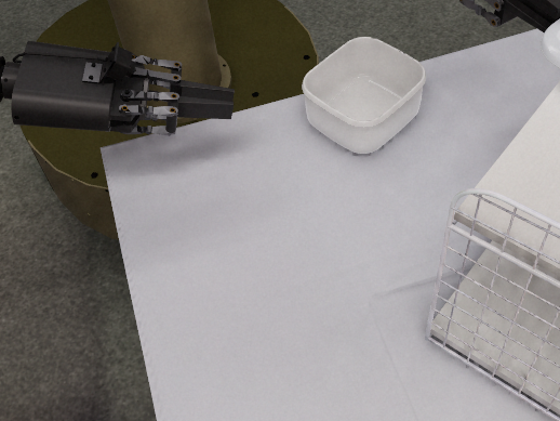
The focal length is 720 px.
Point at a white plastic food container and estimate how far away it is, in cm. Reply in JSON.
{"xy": [358, 81], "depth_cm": 90.6}
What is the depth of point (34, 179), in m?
1.690
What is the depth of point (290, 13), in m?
1.427
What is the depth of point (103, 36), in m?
1.433
